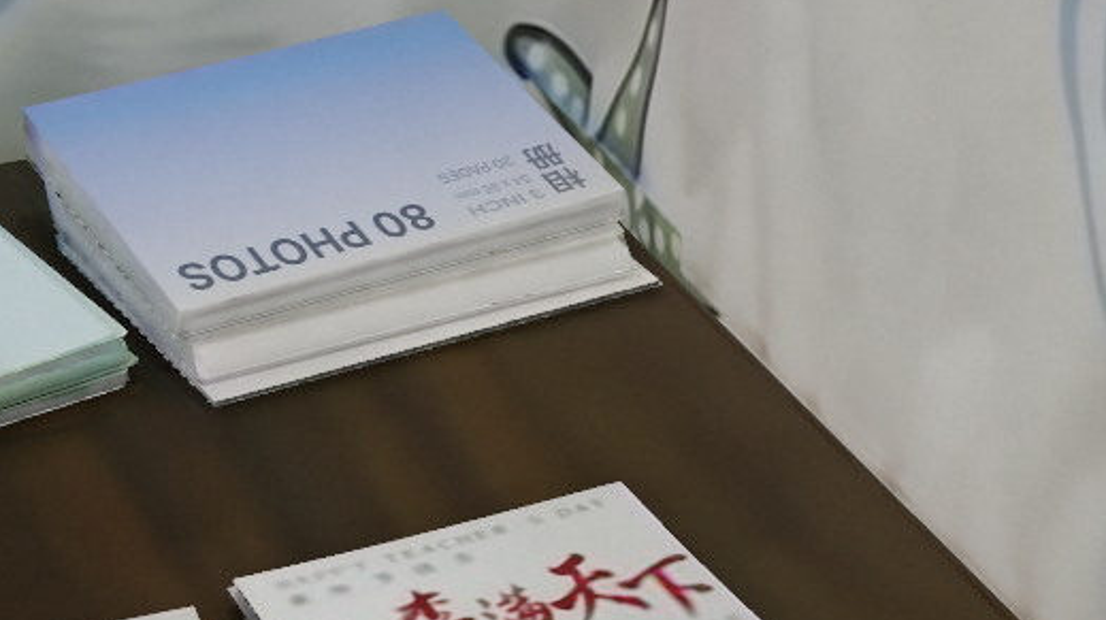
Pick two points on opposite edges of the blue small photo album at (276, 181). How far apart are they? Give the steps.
Actual size ≈ 15.5 cm
Edge pixels: (83, 227), (549, 117)
Size in pixels = √((549 - 83)² + (227 - 117)²) = 479 px
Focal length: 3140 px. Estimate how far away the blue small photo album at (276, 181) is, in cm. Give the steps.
Depth = focal length · actual size / size in pixels = 3140 · 15.5 / 479 = 101.6 cm
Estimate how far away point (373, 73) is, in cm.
103.3
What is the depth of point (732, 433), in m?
0.901
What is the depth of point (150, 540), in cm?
84.1
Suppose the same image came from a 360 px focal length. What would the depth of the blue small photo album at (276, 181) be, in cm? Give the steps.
Depth = focal length · actual size / size in pixels = 360 · 15.5 / 479 = 11.6 cm
